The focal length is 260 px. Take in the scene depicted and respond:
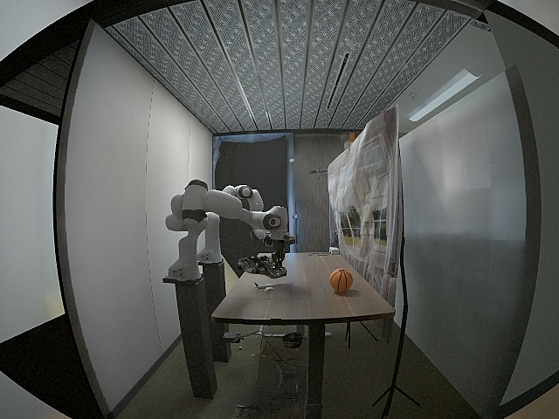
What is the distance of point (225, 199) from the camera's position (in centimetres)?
113.7

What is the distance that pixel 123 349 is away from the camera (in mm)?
1303

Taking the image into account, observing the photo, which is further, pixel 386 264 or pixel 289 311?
pixel 386 264

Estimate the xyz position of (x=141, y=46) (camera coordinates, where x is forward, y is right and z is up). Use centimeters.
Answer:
(133.6, -94.8, 111.6)

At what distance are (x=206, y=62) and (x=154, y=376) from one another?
2.470 meters

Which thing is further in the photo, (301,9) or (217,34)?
(217,34)

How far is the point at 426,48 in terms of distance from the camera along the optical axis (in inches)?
54.60

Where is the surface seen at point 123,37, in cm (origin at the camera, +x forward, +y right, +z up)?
(118.5, -100.9, 111.7)

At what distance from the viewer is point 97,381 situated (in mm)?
971

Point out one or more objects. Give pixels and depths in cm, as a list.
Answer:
- orange ball [341, 281]: 115.8 cm
- black bandana [256, 265]: 163.3 cm

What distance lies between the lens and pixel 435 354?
1.560m

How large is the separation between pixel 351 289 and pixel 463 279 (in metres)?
0.869

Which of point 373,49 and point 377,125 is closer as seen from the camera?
point 377,125

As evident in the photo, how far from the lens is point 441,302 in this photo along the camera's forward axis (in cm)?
160.4

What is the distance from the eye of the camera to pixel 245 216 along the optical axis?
135.2cm

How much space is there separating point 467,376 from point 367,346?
105.0 cm

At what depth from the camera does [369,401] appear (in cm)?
129.9

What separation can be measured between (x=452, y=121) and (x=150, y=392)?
9.365 feet
